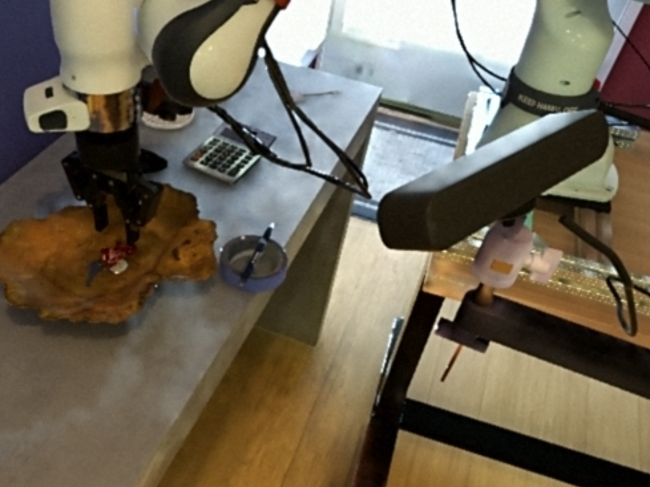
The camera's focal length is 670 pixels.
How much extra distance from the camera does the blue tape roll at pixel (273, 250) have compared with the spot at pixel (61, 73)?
252 mm

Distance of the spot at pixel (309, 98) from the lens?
1366 mm

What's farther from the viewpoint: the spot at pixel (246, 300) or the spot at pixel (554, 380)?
The spot at pixel (554, 380)

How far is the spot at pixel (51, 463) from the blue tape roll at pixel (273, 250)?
431 mm

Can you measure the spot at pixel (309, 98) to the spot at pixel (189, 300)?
613 mm

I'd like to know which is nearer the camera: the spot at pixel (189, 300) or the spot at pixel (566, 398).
The spot at pixel (189, 300)

